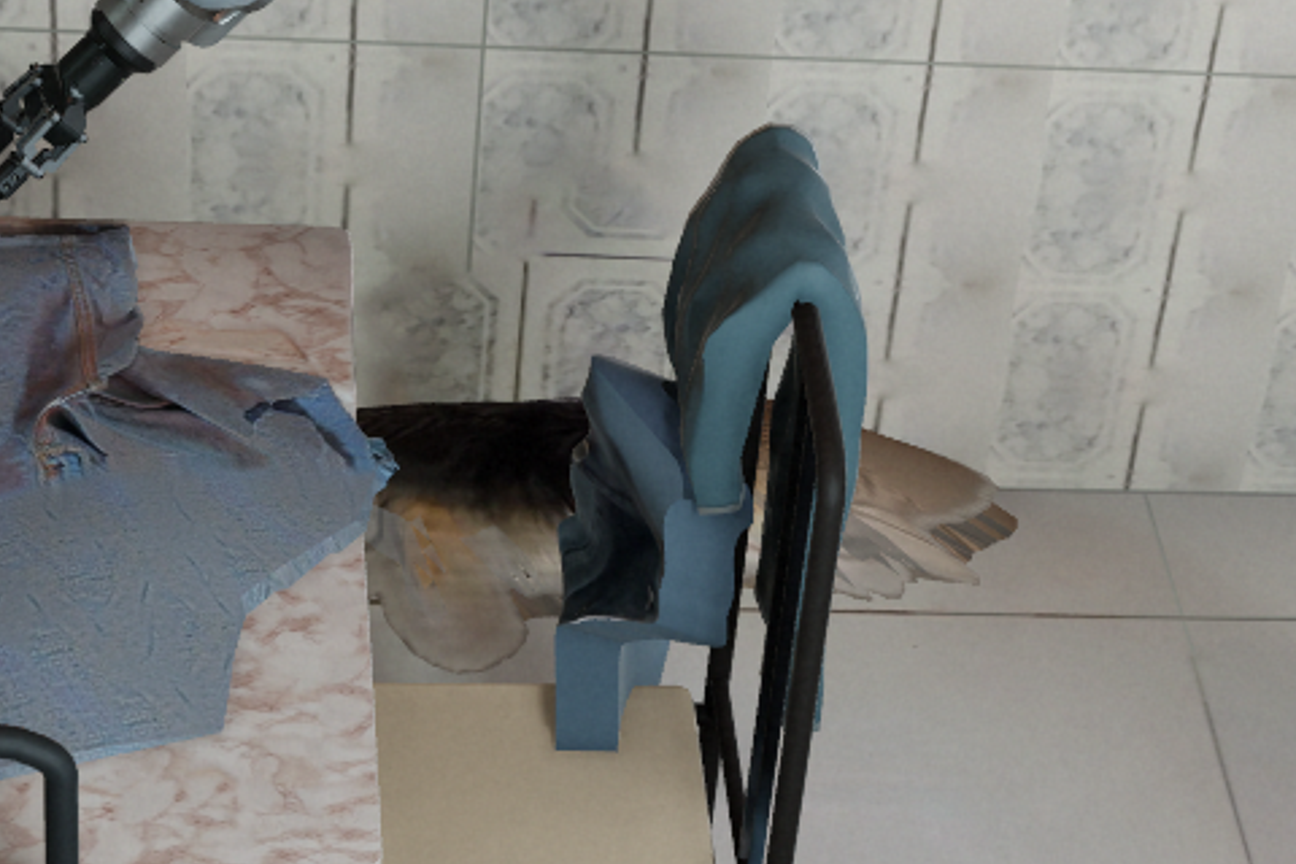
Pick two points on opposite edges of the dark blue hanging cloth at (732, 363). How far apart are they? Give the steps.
Real span ≈ 43.4 cm
Edges: (682, 642), (775, 124)
Span in pixels = √((775 − 682)² + (642 − 124)²) = 526 px
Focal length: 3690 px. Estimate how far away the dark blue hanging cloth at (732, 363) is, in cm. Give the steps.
Depth = focal length × real span / span in pixels = 3690 × 43.4 / 526 = 304.5 cm
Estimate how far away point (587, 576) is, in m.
3.08
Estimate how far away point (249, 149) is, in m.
3.87
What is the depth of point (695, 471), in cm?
291.9
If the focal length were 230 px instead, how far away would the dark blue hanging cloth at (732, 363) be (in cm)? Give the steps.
Depth = focal length × real span / span in pixels = 230 × 43.4 / 526 = 19.0 cm
